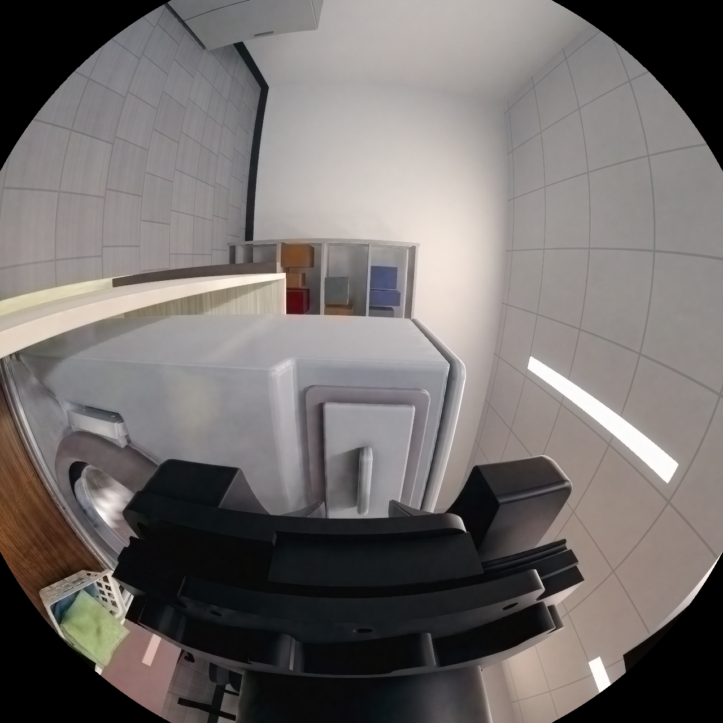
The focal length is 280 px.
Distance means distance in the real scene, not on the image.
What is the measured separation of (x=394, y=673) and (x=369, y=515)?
0.163 meters

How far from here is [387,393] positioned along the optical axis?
14.8 cm

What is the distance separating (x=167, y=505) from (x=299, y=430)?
125mm

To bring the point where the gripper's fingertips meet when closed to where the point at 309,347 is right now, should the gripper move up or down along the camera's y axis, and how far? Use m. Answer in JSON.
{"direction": "up", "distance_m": 0.091}

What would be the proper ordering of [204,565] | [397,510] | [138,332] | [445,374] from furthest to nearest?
[138,332] → [445,374] → [397,510] → [204,565]

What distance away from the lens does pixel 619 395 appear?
4.002 ft

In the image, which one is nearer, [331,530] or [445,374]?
[331,530]

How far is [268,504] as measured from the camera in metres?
0.158

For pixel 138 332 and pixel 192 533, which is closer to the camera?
pixel 192 533

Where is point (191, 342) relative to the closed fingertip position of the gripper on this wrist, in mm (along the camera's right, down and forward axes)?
(-113, -95, 21)

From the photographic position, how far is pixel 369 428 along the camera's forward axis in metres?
0.150

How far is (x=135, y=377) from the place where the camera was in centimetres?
13.0

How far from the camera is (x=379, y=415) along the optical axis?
0.147 meters

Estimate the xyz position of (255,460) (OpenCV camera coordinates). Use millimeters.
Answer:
(-61, 57, 146)

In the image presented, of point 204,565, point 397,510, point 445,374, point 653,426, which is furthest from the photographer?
point 653,426

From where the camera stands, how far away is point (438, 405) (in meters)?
0.154

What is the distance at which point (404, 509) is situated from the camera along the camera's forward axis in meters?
0.110

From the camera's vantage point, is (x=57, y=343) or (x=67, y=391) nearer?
(x=67, y=391)

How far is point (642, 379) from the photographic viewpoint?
1038mm

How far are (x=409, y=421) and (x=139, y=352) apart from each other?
6.86 inches

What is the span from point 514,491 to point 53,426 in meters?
0.343

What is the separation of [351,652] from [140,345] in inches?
8.25

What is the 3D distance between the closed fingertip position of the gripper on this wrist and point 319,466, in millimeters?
35

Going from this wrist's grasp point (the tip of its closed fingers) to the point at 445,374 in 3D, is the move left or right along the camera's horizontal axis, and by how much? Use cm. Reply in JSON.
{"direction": "right", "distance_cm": 4.8}

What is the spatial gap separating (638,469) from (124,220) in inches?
125.17

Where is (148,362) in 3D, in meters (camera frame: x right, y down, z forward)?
(-0.122, 0.001, 0.129)

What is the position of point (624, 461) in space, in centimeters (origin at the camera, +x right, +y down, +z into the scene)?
(159.3, 60.6, 109.2)
